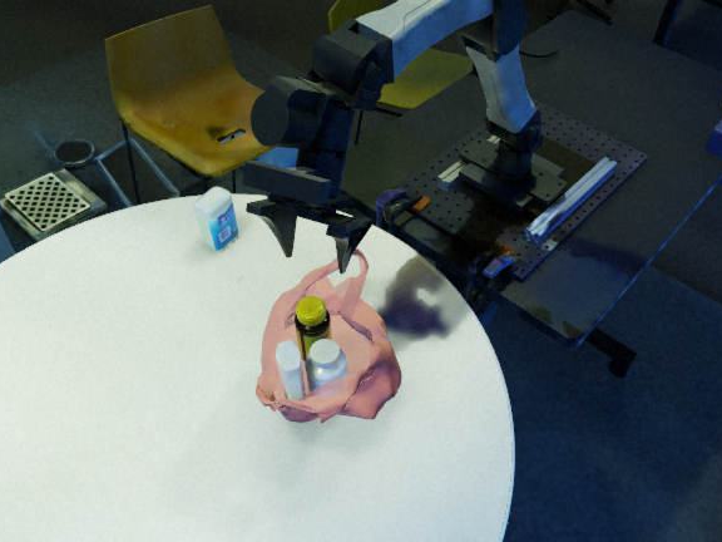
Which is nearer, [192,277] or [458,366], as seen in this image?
[458,366]

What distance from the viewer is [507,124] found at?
1056mm

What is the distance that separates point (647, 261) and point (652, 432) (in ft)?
3.87

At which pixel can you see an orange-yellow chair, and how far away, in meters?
(172, 62), 1.966 meters

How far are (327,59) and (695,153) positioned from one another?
0.95m

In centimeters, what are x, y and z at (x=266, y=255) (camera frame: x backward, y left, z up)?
(-112.3, 15.9, 2.6)

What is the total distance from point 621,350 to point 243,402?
1587 mm

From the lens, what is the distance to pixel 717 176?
1.29 m

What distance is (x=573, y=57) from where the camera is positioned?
1.58 metres

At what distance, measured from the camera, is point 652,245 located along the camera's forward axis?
3.791ft

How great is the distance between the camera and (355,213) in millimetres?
2751

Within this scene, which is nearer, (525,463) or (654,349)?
(525,463)

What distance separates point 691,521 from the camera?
1.89m

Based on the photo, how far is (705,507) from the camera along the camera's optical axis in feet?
6.29

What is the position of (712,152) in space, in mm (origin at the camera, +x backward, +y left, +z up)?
(-1333, -729, 246)

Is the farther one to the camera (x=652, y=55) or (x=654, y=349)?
(x=654, y=349)

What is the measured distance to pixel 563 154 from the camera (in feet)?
4.14

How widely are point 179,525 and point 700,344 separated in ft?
6.82
